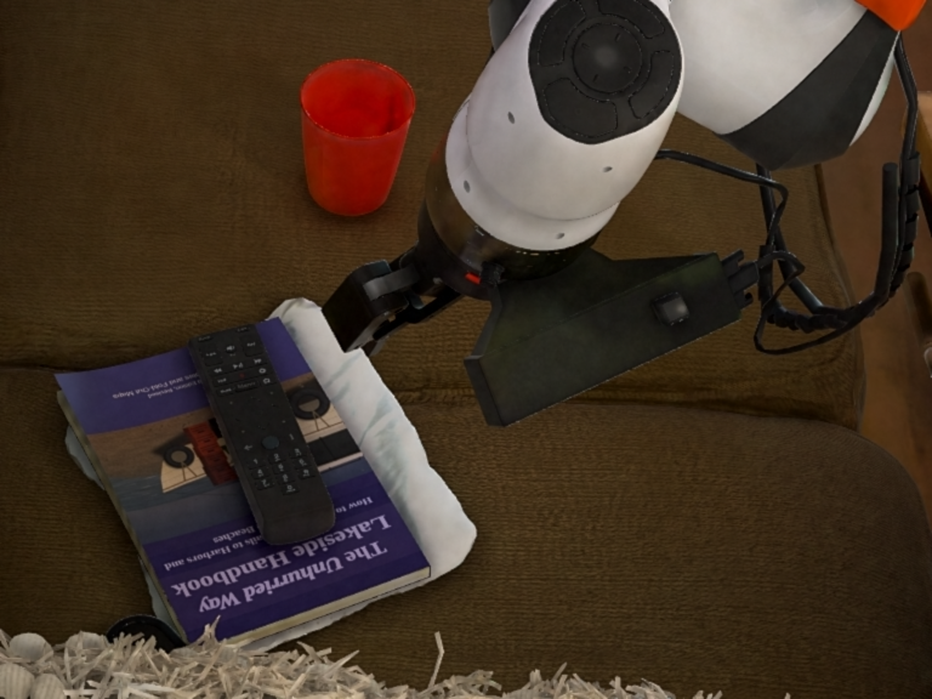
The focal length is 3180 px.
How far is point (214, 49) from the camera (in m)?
2.240
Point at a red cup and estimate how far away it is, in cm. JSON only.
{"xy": [370, 100], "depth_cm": 213.9}
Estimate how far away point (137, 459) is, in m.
1.956
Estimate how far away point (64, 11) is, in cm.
224.6
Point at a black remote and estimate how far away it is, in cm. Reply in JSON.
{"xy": [265, 413], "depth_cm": 196.5}
